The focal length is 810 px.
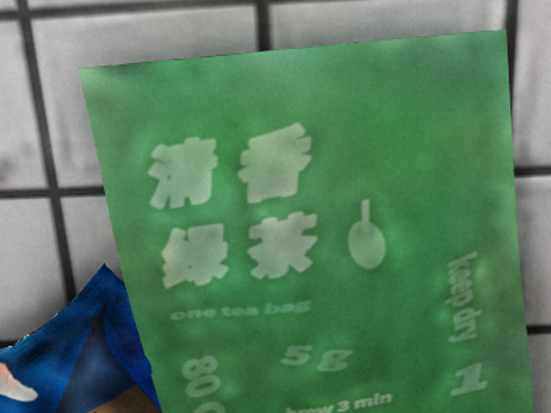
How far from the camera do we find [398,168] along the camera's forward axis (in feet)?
0.506

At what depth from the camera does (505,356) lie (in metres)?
0.174

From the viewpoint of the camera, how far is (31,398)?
16.5 centimetres

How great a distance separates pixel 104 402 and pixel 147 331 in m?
0.019

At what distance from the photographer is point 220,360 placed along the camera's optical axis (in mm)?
163

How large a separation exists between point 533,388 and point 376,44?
89 mm

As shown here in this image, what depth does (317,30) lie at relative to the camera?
15.2 cm

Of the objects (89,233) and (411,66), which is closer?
(411,66)

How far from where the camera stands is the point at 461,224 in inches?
6.37

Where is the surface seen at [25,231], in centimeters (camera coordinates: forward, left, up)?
(17.2, 5.4, -0.5)

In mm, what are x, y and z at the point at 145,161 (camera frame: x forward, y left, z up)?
(148, 24, 8)

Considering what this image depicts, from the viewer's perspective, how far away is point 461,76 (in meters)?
0.152

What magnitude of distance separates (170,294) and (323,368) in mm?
35

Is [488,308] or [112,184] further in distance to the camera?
[488,308]

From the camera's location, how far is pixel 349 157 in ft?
0.498
